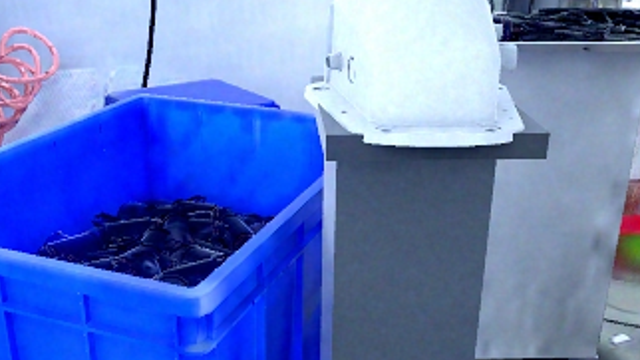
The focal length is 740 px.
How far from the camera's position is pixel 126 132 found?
1.208m

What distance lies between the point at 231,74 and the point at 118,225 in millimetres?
961

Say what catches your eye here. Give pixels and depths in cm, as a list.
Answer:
- big black hank (635, 12): 114.4 cm

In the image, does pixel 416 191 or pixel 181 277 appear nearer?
pixel 416 191

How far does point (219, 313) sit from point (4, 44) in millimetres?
1416

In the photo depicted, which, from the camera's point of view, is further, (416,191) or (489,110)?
(416,191)

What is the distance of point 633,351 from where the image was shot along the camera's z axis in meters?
1.586

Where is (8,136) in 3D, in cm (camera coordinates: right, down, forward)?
(-82.7, -11.6, 195.8)

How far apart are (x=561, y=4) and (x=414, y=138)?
753 mm

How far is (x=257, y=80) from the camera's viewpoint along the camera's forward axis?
195.3cm

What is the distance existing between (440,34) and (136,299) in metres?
0.330

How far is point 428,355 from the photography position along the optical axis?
28.19 inches

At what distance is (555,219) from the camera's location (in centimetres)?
130.9

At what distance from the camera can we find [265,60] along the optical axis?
6.353ft

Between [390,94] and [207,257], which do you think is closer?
[390,94]

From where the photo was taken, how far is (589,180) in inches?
50.64

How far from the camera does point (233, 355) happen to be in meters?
0.712

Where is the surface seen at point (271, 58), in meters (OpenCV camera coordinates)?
(-0.127, -0.314, 1.936)
